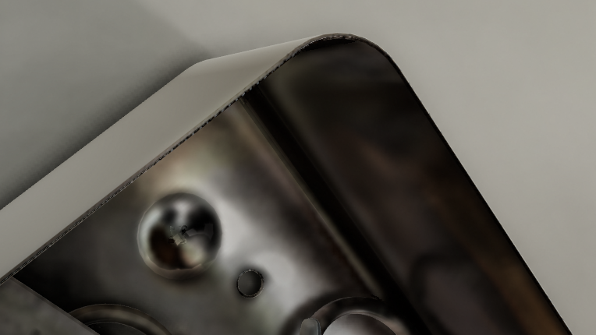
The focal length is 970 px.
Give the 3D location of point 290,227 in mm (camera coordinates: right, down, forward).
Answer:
(-1, 11, 180)

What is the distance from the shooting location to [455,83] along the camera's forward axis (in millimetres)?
196

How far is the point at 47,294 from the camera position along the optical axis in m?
0.17

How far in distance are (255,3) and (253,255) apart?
47 mm

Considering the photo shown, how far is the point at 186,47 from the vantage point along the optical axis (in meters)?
0.17

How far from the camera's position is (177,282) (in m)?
0.17

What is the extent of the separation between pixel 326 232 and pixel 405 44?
1.59 inches

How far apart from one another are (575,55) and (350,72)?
0.09m

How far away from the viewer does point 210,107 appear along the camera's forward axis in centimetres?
11.9

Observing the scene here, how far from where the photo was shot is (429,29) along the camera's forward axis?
193mm

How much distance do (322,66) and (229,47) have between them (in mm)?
40

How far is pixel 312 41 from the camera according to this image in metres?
0.12

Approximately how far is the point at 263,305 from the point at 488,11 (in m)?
0.07

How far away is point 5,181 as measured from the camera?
6.49 inches

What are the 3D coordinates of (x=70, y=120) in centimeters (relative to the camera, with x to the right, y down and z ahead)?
(-3.9, -0.8, 16.8)

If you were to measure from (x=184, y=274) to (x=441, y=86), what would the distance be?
64mm

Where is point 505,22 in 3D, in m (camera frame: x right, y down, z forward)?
(0.043, -0.030, 0.199)

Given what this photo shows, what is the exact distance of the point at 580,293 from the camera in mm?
209
